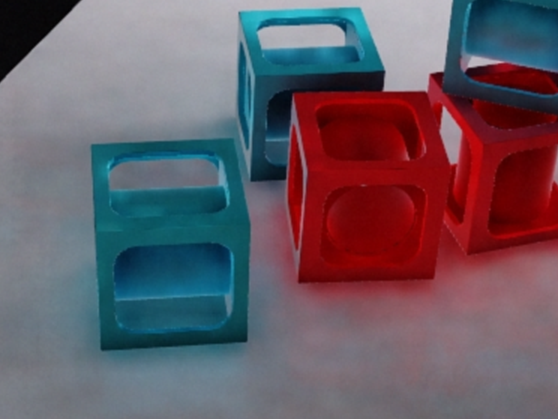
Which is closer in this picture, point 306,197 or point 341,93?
point 306,197

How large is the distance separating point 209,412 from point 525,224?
13.6 cm

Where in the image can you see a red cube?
[392,203]

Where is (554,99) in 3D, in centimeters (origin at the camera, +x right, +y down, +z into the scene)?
(8.8, -3.5, 46.7)

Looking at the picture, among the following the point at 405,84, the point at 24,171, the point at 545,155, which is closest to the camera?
the point at 545,155

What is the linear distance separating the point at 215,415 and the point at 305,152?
87 millimetres

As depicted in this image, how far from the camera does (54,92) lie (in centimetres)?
55.5

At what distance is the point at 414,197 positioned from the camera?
1.495ft

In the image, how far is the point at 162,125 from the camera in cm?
54.0

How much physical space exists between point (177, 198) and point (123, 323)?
0.044 meters

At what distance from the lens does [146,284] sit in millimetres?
434

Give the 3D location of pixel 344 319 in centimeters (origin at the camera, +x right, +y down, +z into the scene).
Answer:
(2.0, 3.4, 45.6)

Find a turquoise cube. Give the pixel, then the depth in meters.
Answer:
[134,244], 0.418 meters

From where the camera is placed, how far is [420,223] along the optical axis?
0.462 meters

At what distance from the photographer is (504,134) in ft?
1.515

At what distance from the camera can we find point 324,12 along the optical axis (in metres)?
0.521

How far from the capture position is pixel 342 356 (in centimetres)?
44.2

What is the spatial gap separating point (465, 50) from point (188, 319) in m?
0.127

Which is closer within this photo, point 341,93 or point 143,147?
point 143,147
